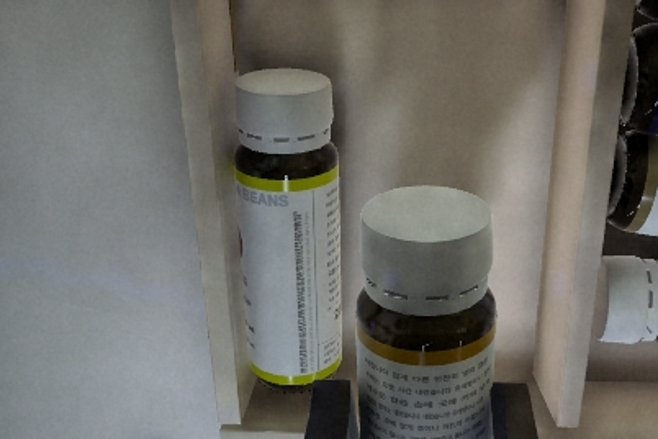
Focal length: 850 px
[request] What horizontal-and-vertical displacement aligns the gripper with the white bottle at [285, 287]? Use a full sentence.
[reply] Aligning the claw with the white bottle at [285, 287] in the gripper frame takes 0.033 metres left and 0.001 metres up.
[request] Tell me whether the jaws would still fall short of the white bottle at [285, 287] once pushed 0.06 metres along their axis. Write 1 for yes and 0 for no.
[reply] 0
